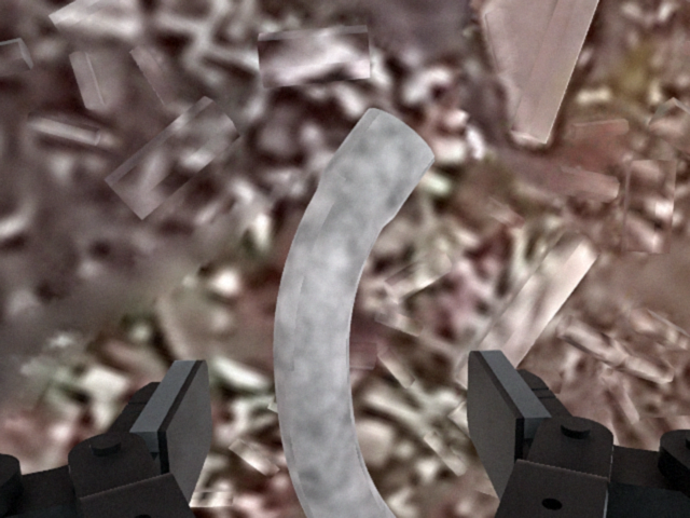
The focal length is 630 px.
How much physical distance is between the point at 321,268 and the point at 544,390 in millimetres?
59

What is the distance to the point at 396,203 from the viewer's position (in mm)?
161

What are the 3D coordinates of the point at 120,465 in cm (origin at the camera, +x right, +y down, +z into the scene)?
(-3.5, 3.3, 10.0)

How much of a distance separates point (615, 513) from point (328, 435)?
0.075 metres

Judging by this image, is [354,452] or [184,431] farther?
[354,452]

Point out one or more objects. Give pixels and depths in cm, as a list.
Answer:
- white curved pipe bend (317, 471): 16.0 cm

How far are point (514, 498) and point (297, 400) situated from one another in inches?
3.35

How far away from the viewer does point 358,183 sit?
0.155 meters

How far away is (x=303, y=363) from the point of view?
157 millimetres

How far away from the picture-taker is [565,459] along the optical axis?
0.099 m

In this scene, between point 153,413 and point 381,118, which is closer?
point 153,413

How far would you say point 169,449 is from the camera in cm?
11.5

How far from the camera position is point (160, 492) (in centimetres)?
8.4

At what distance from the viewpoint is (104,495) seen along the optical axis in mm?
83

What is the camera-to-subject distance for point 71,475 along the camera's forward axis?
9.7cm

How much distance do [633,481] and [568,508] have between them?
0.097 feet

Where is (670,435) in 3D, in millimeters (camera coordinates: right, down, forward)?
(54, 29, 105)
